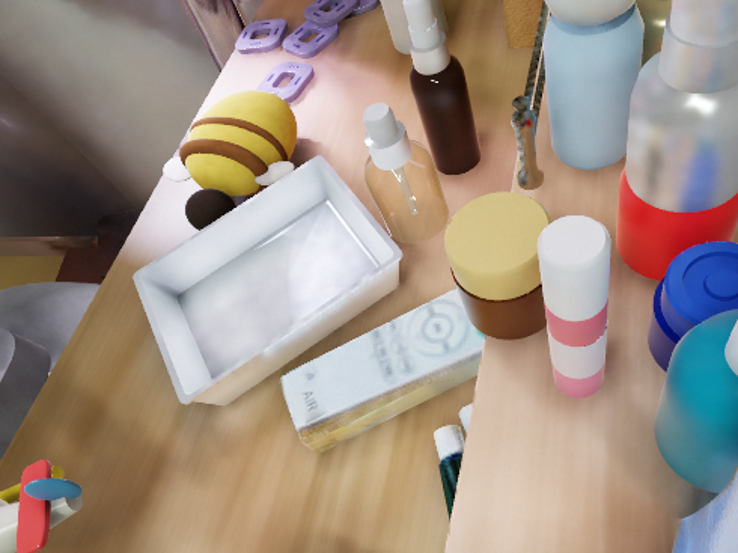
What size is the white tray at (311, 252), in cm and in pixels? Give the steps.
Physical size: about 14.6 cm
Edge pixels: (161, 351), (371, 215)
Size in pixels = sqrt((371 - 161)^2 + (351 - 215)^2) = 250 px
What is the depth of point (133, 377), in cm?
35.9
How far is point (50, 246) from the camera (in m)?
1.485
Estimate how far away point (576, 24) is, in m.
0.180
